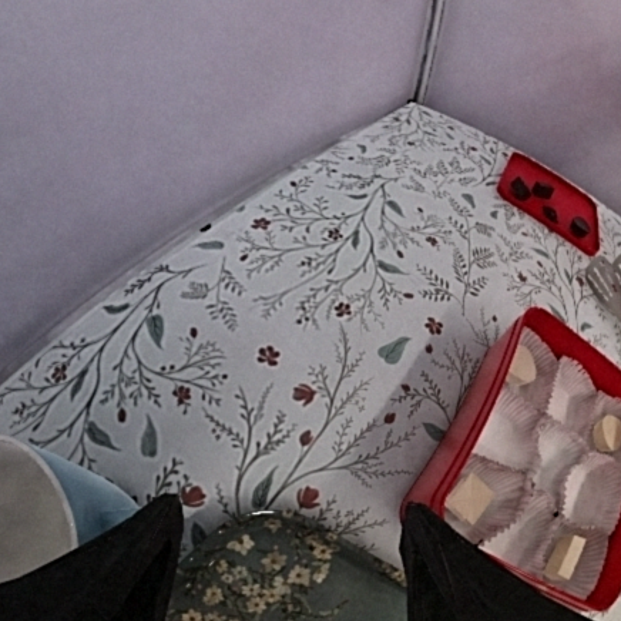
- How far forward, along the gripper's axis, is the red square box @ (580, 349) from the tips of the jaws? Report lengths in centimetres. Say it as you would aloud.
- twelve centimetres
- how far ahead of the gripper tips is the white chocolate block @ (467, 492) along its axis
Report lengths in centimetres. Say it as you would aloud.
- seven centimetres
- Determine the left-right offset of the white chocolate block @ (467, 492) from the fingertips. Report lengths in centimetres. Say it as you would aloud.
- right: eleven centimetres
